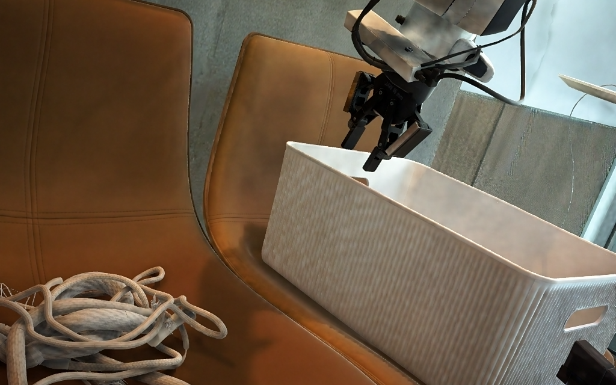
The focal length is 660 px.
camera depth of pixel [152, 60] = 0.78 m
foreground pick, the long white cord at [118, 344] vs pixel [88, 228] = the long white cord at [118, 344]
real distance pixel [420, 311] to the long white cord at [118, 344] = 0.30 m
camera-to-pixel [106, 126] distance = 0.77 m
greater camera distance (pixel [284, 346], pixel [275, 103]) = pixel [275, 103]
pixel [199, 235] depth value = 0.83 m
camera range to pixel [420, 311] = 0.67 m
